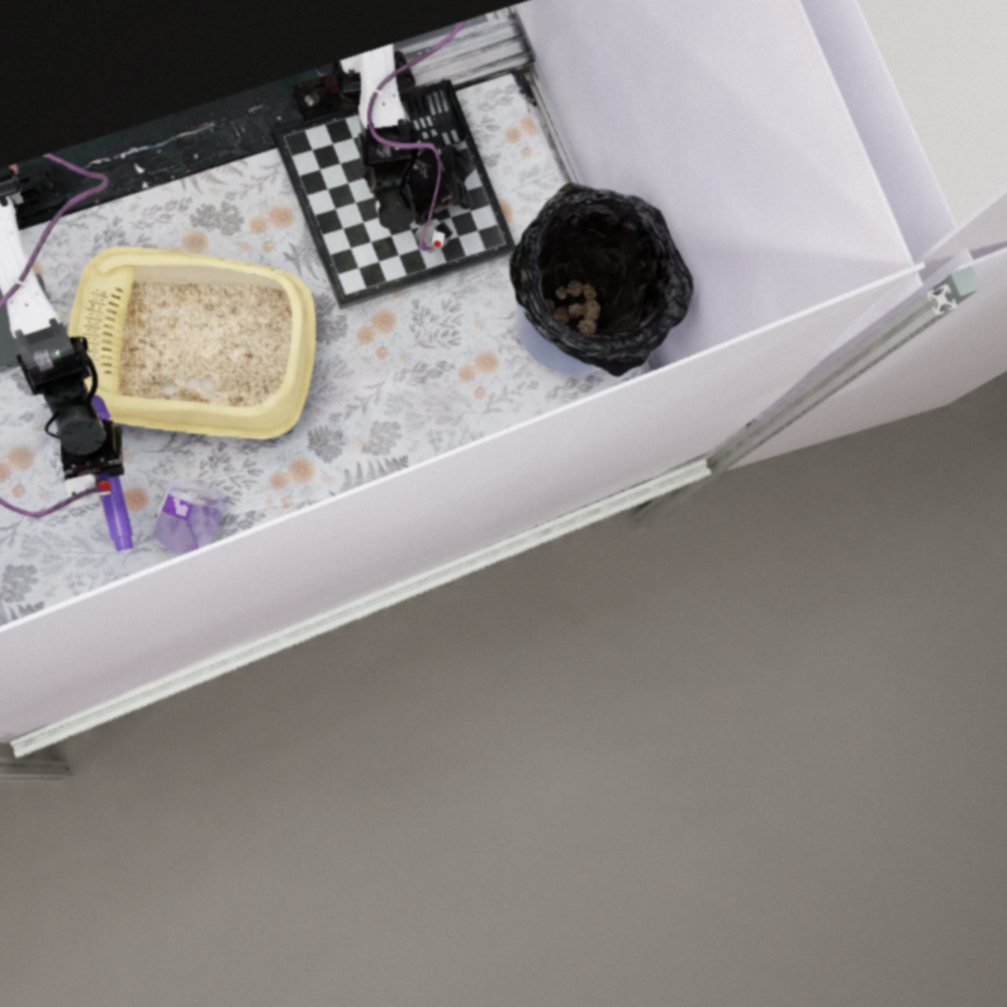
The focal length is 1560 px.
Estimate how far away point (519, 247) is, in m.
2.398
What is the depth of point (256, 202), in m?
2.587
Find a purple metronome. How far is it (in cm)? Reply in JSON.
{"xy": [194, 531], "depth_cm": 236.4}
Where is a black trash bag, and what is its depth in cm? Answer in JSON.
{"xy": [552, 255], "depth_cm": 254.8}
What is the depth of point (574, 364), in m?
2.552
